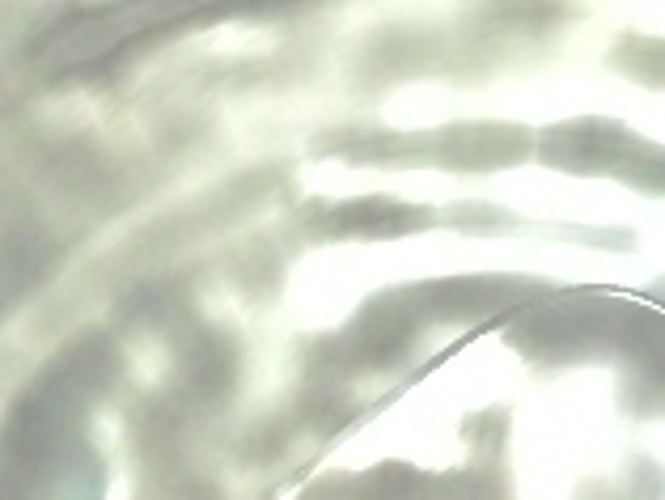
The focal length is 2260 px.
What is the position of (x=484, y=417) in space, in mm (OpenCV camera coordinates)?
(4, 5, 67)

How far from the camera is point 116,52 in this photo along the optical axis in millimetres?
70

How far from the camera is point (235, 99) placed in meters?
0.07

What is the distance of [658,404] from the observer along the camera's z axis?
0.222ft

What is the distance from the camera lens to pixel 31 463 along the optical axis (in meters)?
0.07

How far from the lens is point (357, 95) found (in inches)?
2.78

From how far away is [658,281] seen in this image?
71mm

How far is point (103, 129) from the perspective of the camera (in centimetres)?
7.0

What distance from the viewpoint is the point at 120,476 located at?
68 mm

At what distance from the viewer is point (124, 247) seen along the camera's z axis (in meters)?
0.07

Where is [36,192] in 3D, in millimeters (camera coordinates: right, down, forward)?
(-9, -2, 69)

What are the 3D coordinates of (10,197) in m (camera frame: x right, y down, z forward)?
(-0.010, -0.002, 0.069)
